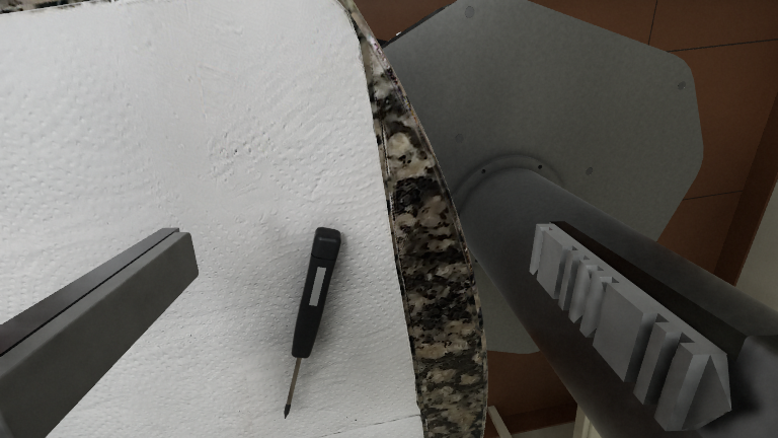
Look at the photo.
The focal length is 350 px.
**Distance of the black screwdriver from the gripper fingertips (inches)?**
3 inches

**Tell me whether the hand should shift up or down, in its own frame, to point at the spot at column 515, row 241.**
Down

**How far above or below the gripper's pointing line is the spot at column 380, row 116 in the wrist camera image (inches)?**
Up: 1 inch

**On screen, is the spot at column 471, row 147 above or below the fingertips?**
Above

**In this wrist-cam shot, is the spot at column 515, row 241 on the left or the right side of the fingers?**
Right

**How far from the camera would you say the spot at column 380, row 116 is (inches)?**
5 inches

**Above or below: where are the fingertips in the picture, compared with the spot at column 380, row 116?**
Below

